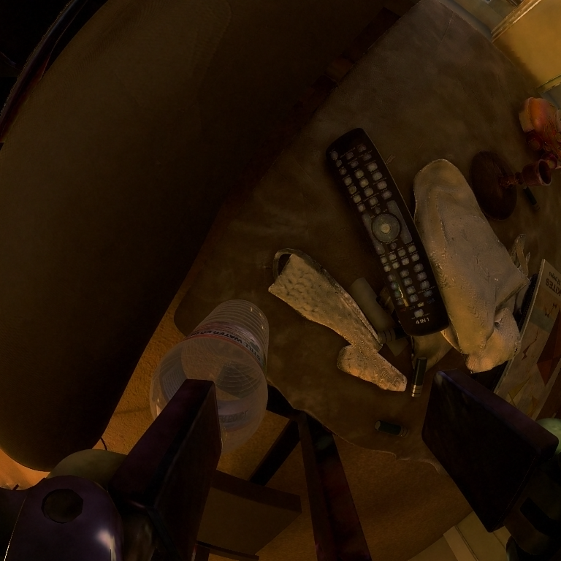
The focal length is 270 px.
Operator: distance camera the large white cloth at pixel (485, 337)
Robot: About 19.6 centimetres
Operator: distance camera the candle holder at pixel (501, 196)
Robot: About 25.4 centimetres
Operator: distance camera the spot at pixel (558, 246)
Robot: About 27.9 centimetres
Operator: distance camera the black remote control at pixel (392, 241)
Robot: About 23.1 centimetres
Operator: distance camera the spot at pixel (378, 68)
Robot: About 24.9 centimetres
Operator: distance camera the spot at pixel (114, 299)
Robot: About 17.2 centimetres
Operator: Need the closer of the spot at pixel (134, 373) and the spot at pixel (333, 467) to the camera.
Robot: The spot at pixel (333, 467)
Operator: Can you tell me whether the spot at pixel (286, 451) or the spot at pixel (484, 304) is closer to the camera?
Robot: The spot at pixel (484, 304)
